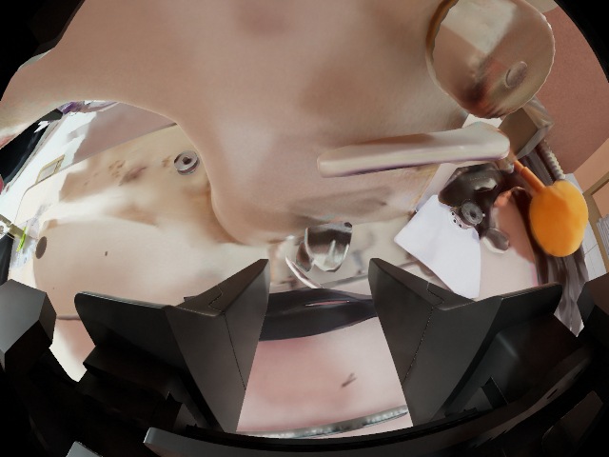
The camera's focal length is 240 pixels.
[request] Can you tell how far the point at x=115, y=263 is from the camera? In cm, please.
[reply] 14.5 cm
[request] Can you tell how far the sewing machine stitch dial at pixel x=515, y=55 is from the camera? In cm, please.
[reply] 3.6 cm
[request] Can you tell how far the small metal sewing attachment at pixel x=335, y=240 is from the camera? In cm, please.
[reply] 14.6 cm
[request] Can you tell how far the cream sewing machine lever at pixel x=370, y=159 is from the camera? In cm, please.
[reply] 7.3 cm
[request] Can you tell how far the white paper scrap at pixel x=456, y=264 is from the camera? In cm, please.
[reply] 14.5 cm
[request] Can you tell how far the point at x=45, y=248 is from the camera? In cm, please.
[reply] 14.6 cm
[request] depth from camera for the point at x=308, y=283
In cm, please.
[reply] 13.4 cm
